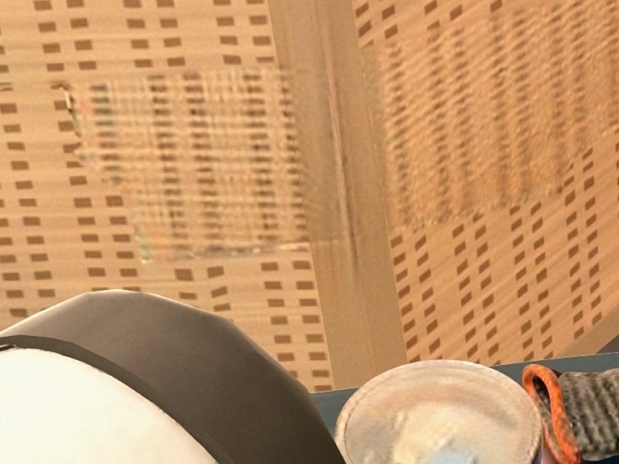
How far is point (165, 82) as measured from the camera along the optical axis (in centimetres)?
217.1

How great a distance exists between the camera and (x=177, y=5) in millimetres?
2122

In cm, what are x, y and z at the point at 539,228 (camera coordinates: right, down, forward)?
(19.1, -0.3, 245.1)

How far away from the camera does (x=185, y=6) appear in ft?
6.962

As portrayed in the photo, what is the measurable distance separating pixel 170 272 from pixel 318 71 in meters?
0.239

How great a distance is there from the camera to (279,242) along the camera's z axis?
2.273m

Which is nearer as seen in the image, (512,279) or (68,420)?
(68,420)

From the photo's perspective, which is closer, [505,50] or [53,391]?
[53,391]

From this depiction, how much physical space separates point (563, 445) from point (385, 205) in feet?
2.737

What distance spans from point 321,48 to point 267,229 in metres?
0.186

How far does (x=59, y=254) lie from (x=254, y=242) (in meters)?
0.153

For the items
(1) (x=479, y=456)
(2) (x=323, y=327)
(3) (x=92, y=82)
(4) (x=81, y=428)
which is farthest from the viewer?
(2) (x=323, y=327)

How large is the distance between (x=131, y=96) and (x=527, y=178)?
38.6cm

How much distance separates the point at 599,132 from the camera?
245.5 cm

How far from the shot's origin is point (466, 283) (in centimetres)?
240.5

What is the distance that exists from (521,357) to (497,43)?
13.31 inches

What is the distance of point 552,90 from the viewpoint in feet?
7.799

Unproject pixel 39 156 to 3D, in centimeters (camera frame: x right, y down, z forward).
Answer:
(-20.4, -5.7, 222.6)

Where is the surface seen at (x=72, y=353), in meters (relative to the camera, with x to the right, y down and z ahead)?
(-0.054, 0.028, 0.670)

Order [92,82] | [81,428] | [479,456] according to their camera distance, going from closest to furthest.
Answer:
[81,428], [479,456], [92,82]

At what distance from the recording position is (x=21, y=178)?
2.241 metres

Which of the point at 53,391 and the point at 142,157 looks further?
the point at 142,157

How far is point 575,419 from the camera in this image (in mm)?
1464
